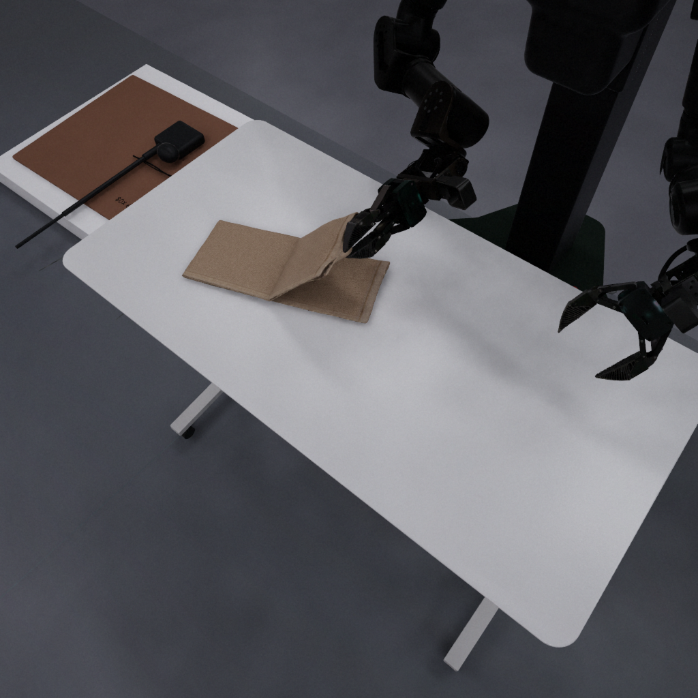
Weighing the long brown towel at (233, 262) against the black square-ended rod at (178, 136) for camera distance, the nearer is the long brown towel.
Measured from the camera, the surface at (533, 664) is 154 centimeters away.
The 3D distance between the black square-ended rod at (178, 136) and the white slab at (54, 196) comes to 54 centimeters.
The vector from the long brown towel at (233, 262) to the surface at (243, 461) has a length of 82 centimeters.
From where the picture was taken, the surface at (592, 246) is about 187 centimeters away.
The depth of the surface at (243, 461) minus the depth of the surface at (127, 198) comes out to -48 centimeters.
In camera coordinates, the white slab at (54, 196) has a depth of 237 centimeters.
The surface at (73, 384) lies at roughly 202 centimeters from the camera.
